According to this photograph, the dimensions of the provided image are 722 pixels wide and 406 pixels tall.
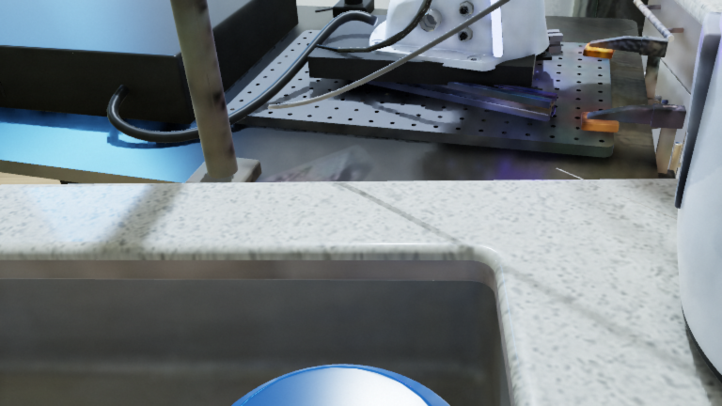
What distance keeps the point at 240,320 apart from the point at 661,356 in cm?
30.6

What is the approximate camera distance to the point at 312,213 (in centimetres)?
50.3

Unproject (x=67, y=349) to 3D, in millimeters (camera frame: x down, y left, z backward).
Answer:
(124, 250, -551)

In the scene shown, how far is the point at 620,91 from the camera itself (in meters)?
0.813

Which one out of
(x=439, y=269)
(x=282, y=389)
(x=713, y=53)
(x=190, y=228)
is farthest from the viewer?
(x=190, y=228)

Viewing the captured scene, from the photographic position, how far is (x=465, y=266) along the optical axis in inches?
18.15

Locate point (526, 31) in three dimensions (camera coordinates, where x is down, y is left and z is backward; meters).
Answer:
(-0.200, -0.193, -0.754)

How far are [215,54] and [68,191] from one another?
7.02 inches

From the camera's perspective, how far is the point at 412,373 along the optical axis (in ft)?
1.728

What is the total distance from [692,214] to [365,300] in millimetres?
243

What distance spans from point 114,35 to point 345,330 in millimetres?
533

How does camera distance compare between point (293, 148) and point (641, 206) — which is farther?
point (293, 148)

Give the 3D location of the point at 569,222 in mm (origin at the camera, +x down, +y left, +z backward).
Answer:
(14, -153, -474)

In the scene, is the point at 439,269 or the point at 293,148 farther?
the point at 293,148

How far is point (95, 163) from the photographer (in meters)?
0.728

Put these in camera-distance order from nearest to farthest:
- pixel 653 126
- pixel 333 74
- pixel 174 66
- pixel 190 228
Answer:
1. pixel 190 228
2. pixel 653 126
3. pixel 174 66
4. pixel 333 74

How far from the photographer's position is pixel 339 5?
1.108 meters

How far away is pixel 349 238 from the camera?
474 mm

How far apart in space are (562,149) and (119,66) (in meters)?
0.522

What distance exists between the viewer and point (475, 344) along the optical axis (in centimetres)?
51.1

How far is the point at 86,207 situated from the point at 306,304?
7.83 inches

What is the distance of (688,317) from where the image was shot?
14.29 inches
